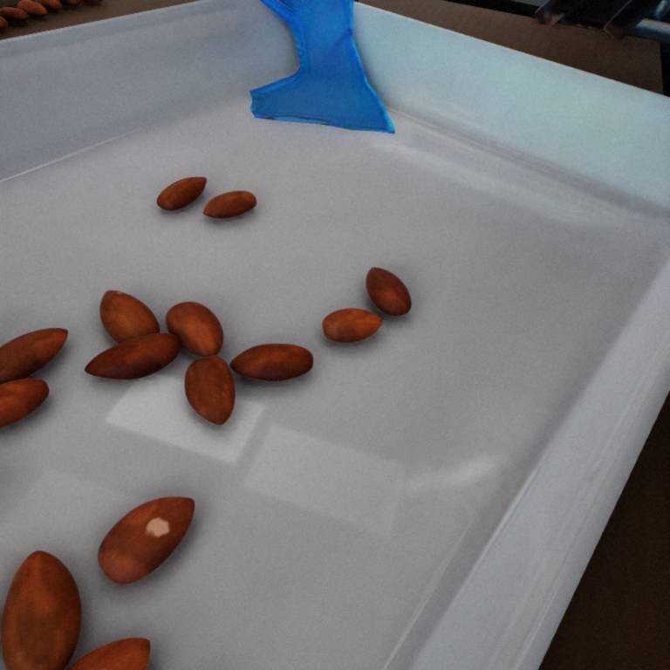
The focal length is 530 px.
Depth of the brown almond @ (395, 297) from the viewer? Looks like 16 cm.
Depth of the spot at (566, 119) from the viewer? Looks like 23 cm.
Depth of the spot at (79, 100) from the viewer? Looks like 22 cm.
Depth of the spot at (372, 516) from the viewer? Looks like 12 cm.
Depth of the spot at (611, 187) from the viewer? Looks like 23 cm.
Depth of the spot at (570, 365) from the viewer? Looks like 16 cm.
